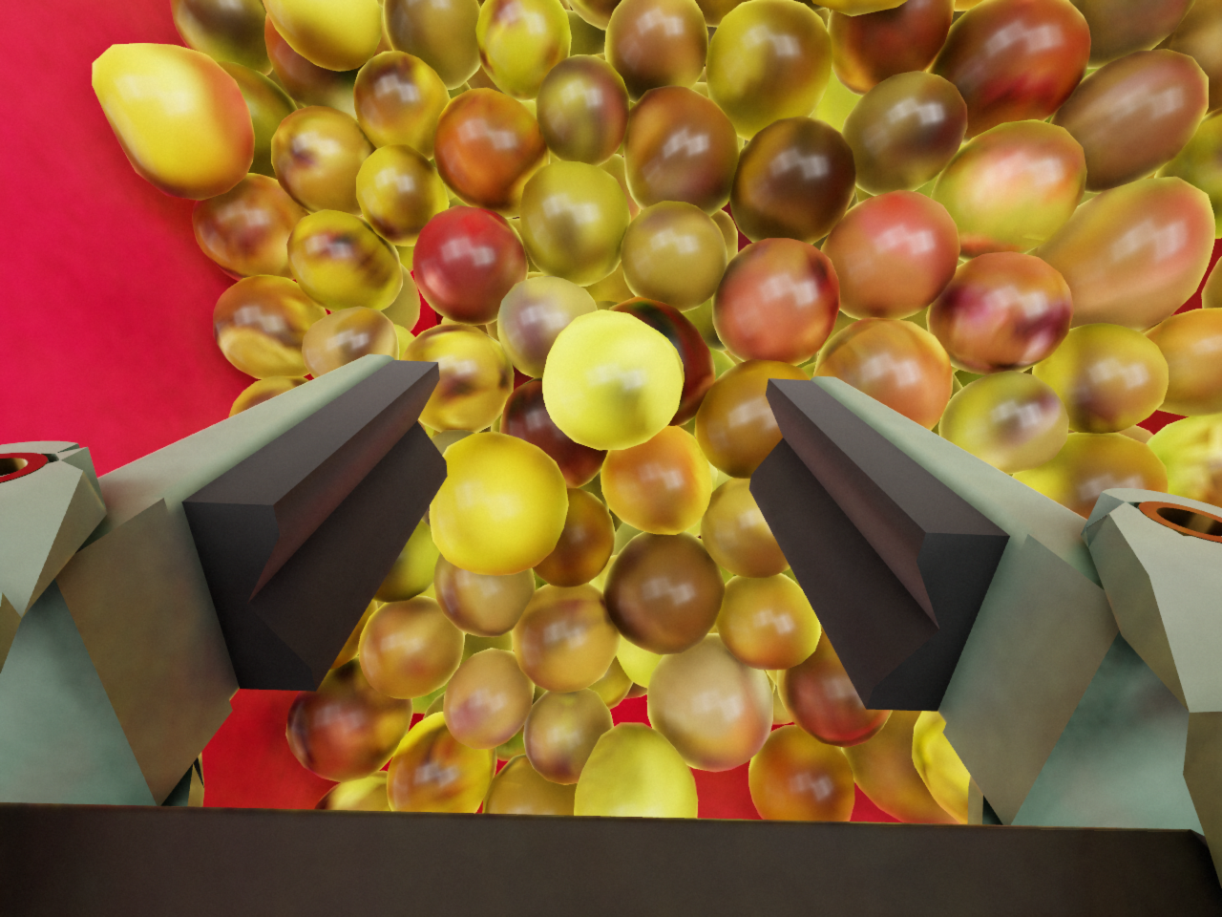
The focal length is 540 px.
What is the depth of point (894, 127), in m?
0.15
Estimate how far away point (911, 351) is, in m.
0.14
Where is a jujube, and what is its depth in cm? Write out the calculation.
Position in the image: (612, 359)
Opposite edges: (551, 346), (671, 419)
Apparent span = √((671 − 551)² + (419 − 346)²) = 140 px
Physical span ≈ 3.3 cm
Depth = focal length × physical span ÷ apparent span = 540 × 3.3 ÷ 140 = 12.7 cm
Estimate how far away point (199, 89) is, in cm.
13.6
